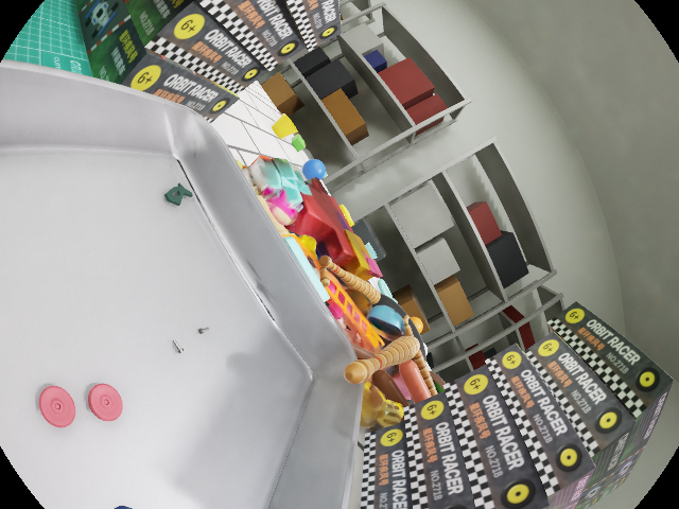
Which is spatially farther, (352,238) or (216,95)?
(352,238)

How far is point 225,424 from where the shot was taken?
10.2 cm

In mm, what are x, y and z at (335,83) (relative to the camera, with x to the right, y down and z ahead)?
(-26, -1189, 1605)

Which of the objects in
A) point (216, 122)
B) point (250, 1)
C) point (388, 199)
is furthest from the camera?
point (388, 199)

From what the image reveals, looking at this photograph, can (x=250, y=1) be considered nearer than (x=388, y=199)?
Yes

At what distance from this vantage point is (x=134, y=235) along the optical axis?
0.357 feet

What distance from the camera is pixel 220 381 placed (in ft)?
0.380

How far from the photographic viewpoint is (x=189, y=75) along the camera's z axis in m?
0.146

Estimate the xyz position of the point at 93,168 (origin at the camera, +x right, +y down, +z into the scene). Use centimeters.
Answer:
(-12.9, -4.6, 9.4)

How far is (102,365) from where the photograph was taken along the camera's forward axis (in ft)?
0.215

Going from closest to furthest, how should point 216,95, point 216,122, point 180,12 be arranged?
point 180,12 < point 216,95 < point 216,122

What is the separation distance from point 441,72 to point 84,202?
196.8cm

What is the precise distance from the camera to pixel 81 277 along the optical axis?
72mm

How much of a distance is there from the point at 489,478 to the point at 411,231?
1650 mm

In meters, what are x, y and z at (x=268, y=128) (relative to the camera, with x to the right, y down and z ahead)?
(-0.141, -0.251, 0.485)

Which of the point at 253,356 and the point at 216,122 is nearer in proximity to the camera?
the point at 253,356

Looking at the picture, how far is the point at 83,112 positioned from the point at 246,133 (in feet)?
0.974

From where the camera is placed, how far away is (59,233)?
67 mm

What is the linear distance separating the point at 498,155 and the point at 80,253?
6.223 feet

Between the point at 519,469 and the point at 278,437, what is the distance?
149 millimetres

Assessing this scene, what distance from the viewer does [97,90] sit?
0.075 meters

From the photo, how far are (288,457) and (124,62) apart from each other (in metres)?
0.258

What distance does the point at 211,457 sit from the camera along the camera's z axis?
0.274 ft
